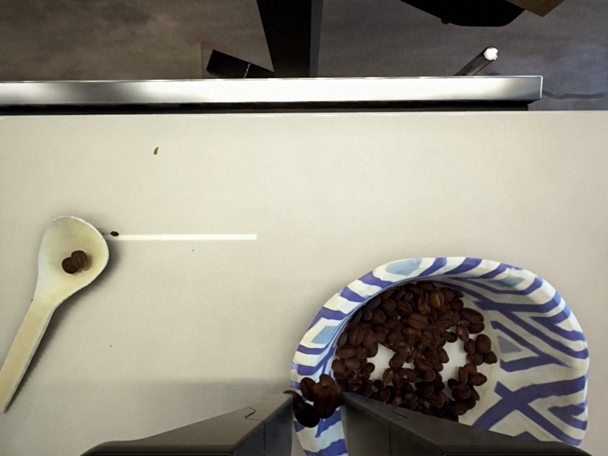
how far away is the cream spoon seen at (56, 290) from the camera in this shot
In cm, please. ~15.1 cm
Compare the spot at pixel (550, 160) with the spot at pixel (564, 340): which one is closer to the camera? The spot at pixel (564, 340)
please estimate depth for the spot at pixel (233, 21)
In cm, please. ~94.4 cm
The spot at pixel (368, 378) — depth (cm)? ~15.6 cm
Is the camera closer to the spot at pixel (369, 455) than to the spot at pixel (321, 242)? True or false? True
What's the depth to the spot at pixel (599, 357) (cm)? ~16.3 cm
